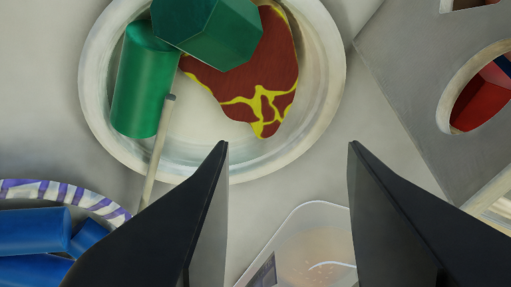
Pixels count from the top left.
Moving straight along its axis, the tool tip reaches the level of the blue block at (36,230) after 14.8 centimetres.
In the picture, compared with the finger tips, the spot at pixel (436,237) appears lower.
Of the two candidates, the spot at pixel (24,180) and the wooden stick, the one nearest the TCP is the wooden stick.
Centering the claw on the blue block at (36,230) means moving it 14.8 centimetres to the left and 10.2 centimetres down.
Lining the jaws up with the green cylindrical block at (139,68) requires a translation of 6.8 centimetres to the left and 0.7 centimetres up.
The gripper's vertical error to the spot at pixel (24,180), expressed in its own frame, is 5.9 centimetres down.
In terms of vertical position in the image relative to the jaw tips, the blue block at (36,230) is further down.
